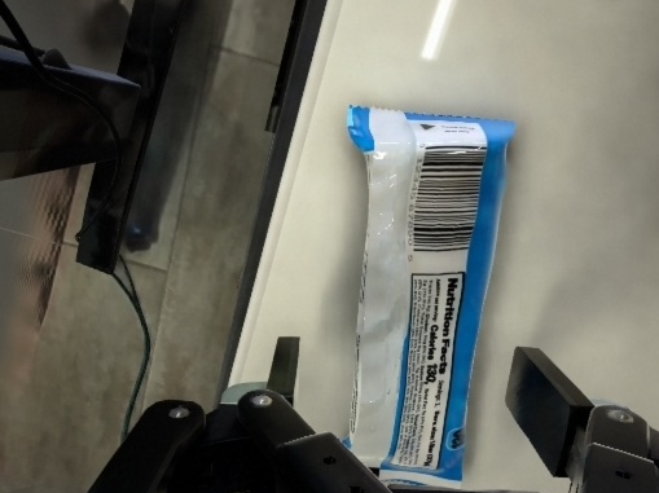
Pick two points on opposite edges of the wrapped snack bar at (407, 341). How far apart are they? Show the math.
True size ~ 13.1 cm
Edges: (393, 481), (432, 114)
Size in the image = sqrt((432 - 393)**2 + (481 - 114)**2) = 369 px
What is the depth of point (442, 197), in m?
0.14
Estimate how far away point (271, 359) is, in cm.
18.3
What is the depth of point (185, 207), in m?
1.03
